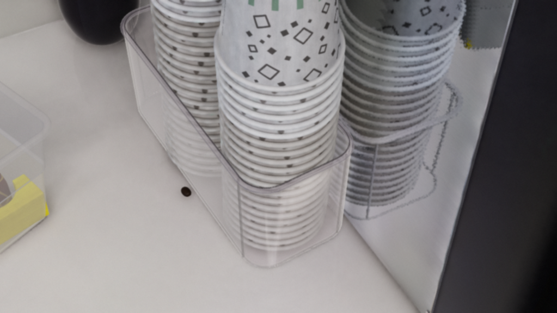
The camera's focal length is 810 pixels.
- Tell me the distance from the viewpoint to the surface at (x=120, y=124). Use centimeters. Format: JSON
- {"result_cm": 78.2}
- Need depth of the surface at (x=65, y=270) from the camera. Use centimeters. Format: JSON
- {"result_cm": 67.0}
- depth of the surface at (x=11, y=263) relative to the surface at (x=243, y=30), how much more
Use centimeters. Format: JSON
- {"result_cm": 16.6}
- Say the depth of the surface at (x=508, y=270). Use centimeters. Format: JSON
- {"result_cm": 49.9}
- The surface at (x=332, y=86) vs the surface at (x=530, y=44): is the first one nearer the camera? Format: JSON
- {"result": false}
